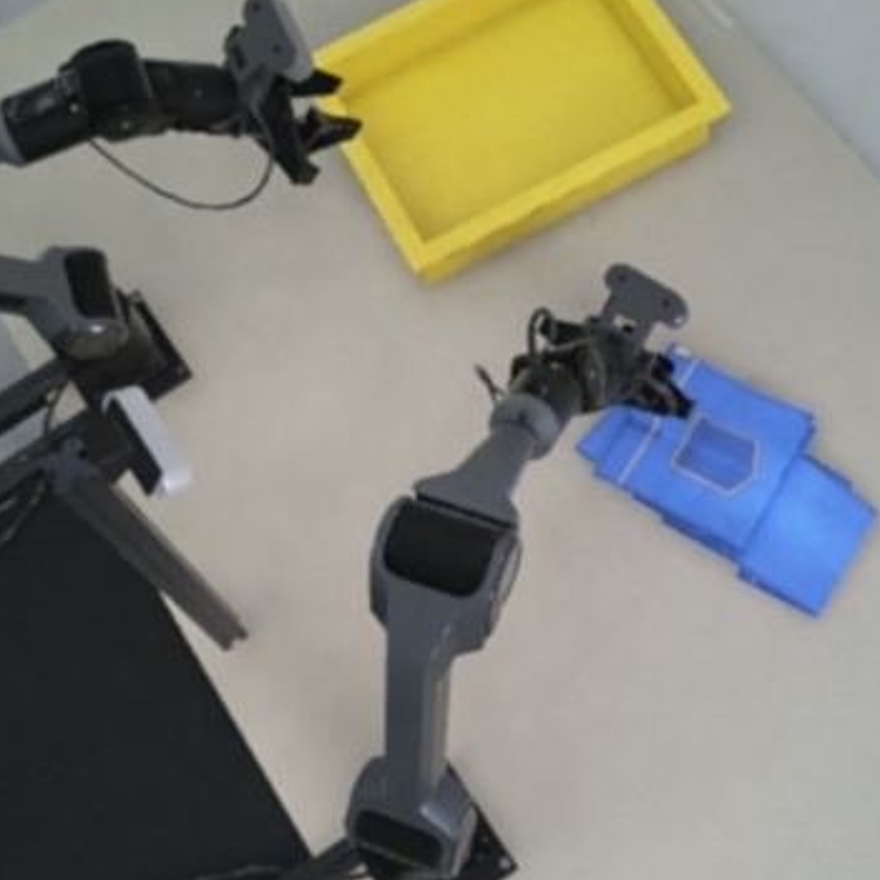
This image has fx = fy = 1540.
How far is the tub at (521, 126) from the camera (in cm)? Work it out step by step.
Physical span ≈ 36.2 cm
Edges: (359, 175), (665, 17)
Span in the image = √((665 − 359)² + (175 − 17)²) = 344 px
Distance = focal length × physical span ÷ span in the image = 1540 × 36.2 ÷ 344 = 162.1 cm
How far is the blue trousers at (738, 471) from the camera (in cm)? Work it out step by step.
Physical span ≈ 16.5 cm
Edges: (691, 538), (788, 402)
Span in the image = √((788 − 691)² + (538 − 402)²) = 167 px
Distance = focal length × physical span ÷ span in the image = 1540 × 16.5 ÷ 167 = 152.2 cm
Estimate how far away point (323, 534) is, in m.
1.55
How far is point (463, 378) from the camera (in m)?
1.58
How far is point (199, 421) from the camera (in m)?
1.61
